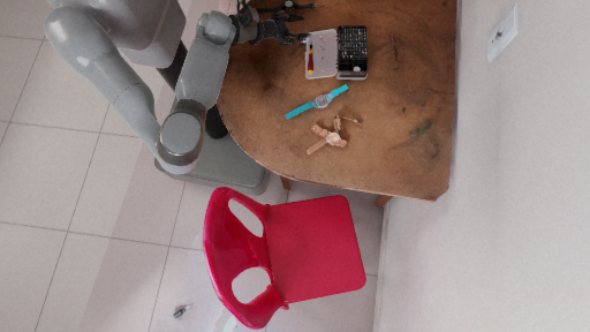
Q: I want the one farther from the camera, the rose gold link watch @ column 331, row 136 or the red chair.
A: The red chair
Q: What's the black bit case's width (millimeters)?
A: Approximately 197 millimeters
